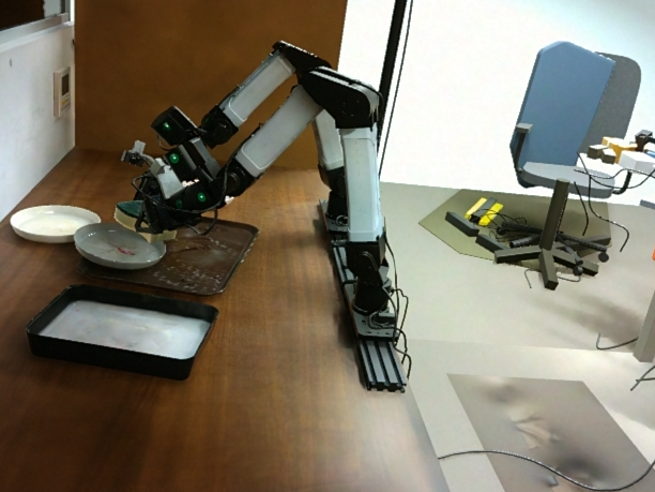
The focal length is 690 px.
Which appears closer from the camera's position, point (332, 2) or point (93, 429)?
point (93, 429)

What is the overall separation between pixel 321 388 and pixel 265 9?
1.329m

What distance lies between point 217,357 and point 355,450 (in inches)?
11.50

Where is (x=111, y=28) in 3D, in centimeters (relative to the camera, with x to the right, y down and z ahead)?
(-63.2, -63.7, 199.5)

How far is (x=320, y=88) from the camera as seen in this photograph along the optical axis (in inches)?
42.88

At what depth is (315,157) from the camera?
7.277 feet

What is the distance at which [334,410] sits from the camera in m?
1.019

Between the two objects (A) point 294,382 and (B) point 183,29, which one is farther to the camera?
(B) point 183,29

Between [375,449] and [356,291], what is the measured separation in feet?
1.129

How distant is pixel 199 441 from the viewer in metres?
0.911

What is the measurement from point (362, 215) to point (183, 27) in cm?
113.9

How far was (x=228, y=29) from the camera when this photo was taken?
2.027 metres

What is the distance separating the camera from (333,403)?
3.390 feet

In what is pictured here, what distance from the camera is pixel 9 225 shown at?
1486 millimetres

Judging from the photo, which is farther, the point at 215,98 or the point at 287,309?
the point at 215,98

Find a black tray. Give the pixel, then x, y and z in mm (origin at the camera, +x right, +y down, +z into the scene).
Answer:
[119, 342], at (-332, 154, 1087)

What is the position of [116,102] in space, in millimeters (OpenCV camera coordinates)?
(-647, -439, 2084)

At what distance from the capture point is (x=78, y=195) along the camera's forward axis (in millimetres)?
1718
